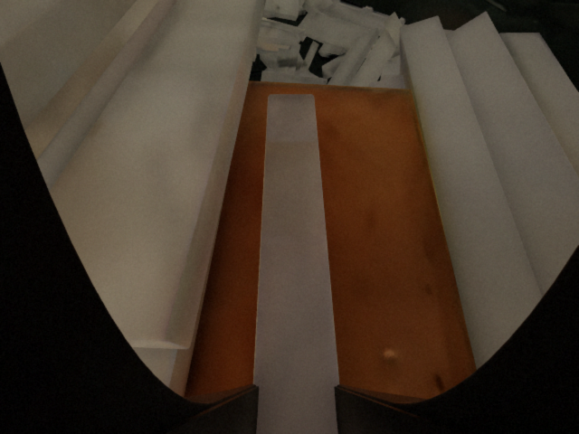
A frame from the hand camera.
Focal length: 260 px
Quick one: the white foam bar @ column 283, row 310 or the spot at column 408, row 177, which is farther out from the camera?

The spot at column 408, row 177.

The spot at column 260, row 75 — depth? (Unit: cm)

About 149.7 cm.

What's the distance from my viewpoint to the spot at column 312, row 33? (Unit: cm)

About 140.4 cm.

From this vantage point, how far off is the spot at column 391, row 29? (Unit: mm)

About 964 mm.

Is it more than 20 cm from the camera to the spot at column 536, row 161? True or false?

True.

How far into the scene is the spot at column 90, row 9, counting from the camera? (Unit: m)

About 0.166 m.

